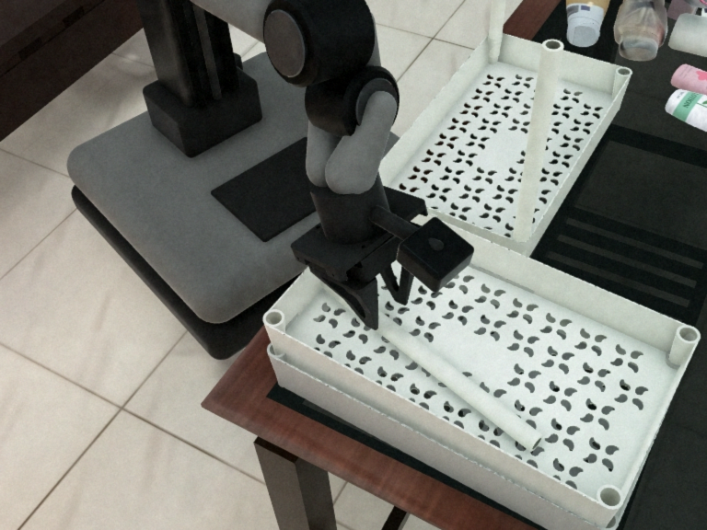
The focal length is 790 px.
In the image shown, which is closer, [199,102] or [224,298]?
[224,298]

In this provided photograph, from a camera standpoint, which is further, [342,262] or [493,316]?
[493,316]

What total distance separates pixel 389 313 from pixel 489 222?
0.615 feet

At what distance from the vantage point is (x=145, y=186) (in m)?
1.302

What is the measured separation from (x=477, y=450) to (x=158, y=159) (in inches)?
35.46

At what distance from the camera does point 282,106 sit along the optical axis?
1423 mm

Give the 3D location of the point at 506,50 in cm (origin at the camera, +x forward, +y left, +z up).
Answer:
(102.6, -19.9, 27.9)

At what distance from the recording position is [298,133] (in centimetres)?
137.1

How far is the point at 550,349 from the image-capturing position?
745 mm

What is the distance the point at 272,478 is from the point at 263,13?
479 mm

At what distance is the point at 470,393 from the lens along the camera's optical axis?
65.9 centimetres

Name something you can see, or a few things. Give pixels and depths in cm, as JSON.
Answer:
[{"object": "translucent bottle", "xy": [648, 9], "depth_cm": 106.5}, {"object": "white pole", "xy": [420, 349], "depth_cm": 68.9}, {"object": "stacked white trays", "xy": [593, 312], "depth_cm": 71.4}, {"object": "white perforated tray", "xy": [395, 171], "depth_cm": 90.5}]

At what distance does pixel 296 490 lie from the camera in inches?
31.92

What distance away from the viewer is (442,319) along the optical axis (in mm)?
729

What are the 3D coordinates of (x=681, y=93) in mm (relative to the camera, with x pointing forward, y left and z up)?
(964, -400, 209)

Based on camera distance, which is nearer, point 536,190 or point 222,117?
point 536,190

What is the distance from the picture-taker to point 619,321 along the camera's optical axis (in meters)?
0.703

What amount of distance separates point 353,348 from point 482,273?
0.490ft
